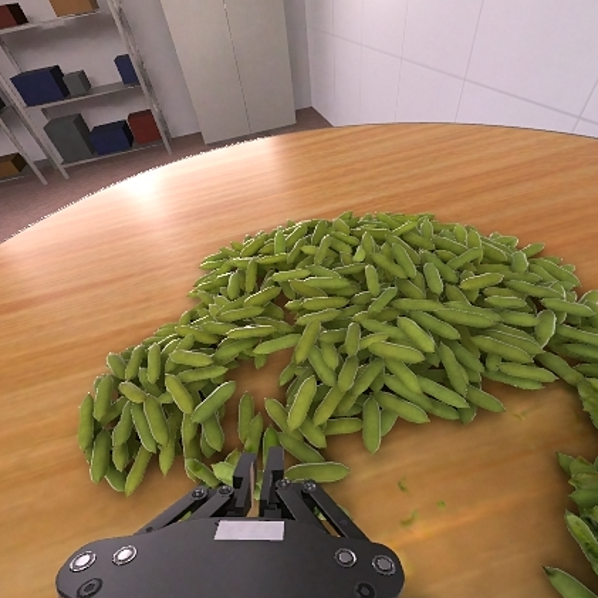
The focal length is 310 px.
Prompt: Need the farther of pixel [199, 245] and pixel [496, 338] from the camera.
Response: pixel [199, 245]

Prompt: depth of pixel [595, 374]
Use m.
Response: 0.234 metres

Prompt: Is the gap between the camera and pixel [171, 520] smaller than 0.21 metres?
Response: yes

